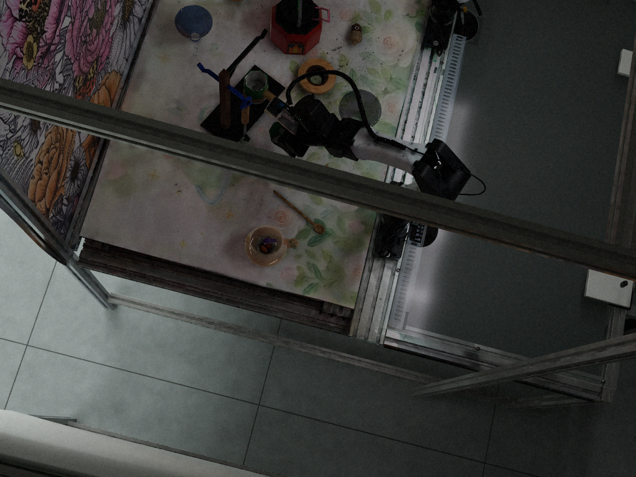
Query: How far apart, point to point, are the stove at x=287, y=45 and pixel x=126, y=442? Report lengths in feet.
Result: 3.5
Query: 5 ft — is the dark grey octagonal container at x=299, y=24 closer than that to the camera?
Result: No.
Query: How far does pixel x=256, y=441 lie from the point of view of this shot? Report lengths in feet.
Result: 8.3
